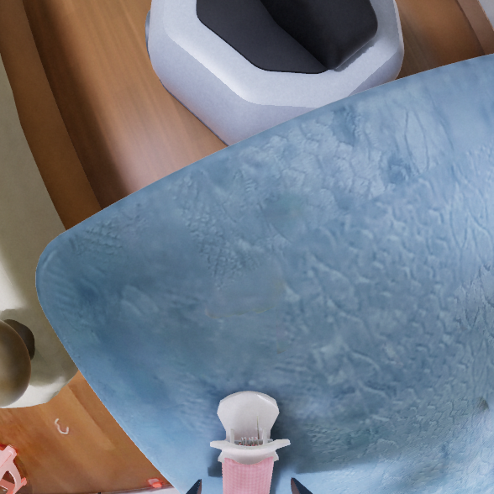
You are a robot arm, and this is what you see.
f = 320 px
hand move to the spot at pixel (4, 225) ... Left by 33.7 cm; up by 18.9 cm; forward by 21.6 cm.
